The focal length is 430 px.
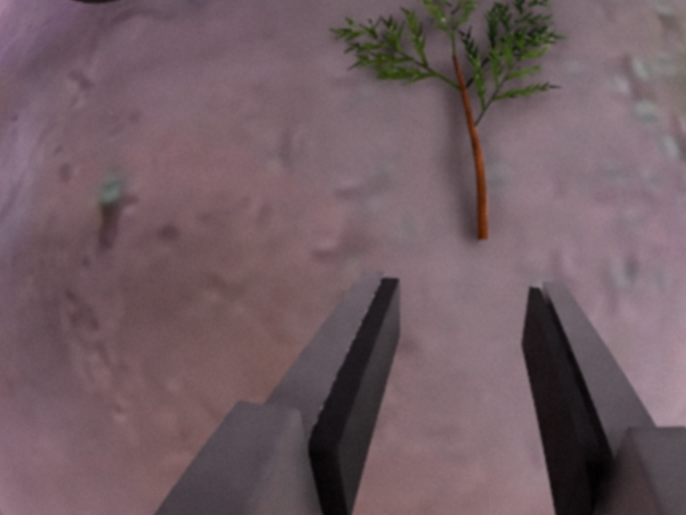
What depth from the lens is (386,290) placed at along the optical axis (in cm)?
7.3

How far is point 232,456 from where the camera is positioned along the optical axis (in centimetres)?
3.1

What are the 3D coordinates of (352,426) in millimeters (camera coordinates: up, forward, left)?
(-18, 44, -1)

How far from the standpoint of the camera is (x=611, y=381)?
0.138ft

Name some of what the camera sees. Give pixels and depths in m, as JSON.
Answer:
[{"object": "loose twig", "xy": [482, 213], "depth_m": 0.147}]

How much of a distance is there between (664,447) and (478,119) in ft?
0.476

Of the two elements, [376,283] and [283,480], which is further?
[376,283]

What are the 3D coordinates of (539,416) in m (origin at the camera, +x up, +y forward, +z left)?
(-0.022, 0.053, -0.027)

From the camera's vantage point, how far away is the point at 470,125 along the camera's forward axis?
0.497ft

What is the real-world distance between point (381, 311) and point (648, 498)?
4.7 centimetres

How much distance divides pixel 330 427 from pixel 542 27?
0.579 feet

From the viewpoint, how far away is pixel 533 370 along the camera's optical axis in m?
0.062

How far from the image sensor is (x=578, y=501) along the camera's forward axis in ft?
0.108

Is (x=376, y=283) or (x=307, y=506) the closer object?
(x=307, y=506)

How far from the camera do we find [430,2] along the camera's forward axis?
167 millimetres

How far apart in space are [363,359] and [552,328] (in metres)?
0.028

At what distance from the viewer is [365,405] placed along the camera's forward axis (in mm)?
51

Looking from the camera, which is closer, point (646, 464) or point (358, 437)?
point (646, 464)
